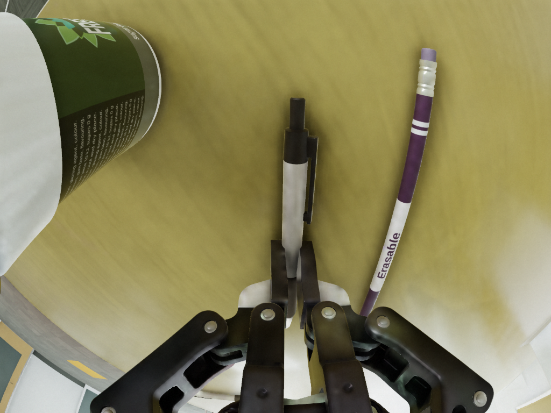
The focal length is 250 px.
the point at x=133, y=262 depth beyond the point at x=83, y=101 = 9.5 centimetres
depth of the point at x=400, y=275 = 14.0 centimetres
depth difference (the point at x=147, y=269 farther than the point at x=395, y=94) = 5.5 centimetres
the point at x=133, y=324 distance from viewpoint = 18.2 centimetres
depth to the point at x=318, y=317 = 8.1 centimetres
